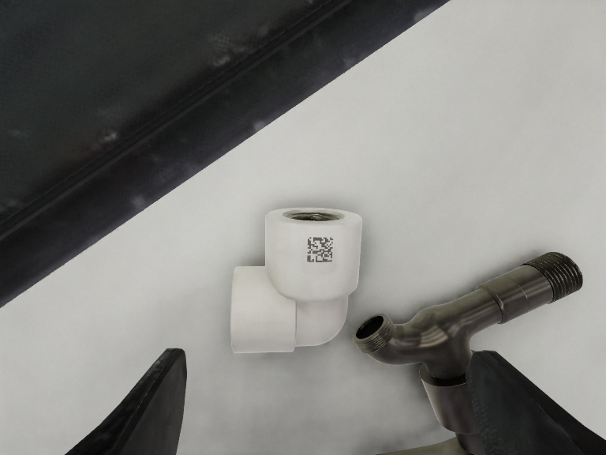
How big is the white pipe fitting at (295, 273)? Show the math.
Actual span ≈ 5.6 cm
Endpoints: (290, 351), (300, 207)
Span in pixels = √((300 - 290)² + (351 - 207)²) = 144 px
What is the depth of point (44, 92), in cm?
13.2
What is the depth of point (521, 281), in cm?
15.3
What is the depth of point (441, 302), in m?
0.168
